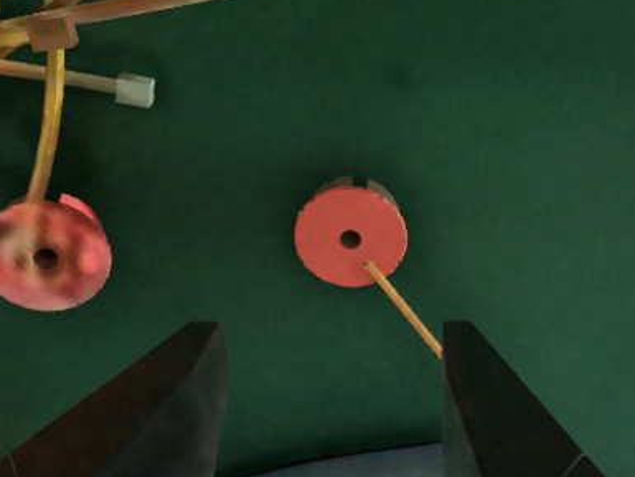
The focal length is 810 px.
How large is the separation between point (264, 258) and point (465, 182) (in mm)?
40

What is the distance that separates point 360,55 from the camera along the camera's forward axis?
134 mm

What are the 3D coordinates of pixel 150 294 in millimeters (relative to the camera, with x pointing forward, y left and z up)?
(161, 31, -11)

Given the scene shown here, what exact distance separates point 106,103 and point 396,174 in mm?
50

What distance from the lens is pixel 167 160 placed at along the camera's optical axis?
0.147 metres

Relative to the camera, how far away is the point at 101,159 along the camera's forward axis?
0.148 metres

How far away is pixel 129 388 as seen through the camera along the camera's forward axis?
0.093 m

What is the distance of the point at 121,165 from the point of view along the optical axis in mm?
148

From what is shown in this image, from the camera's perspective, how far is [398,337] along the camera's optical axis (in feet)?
0.525

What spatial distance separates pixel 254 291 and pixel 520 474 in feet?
0.300

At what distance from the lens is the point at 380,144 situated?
0.462ft

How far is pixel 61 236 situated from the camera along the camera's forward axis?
135 millimetres

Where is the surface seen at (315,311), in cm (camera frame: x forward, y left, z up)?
(15.9, 0.0, -1.4)

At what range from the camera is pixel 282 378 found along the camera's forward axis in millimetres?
168

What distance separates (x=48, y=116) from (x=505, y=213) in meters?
0.076

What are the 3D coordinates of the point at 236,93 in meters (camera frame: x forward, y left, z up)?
(0.139, 0.013, 0.024)
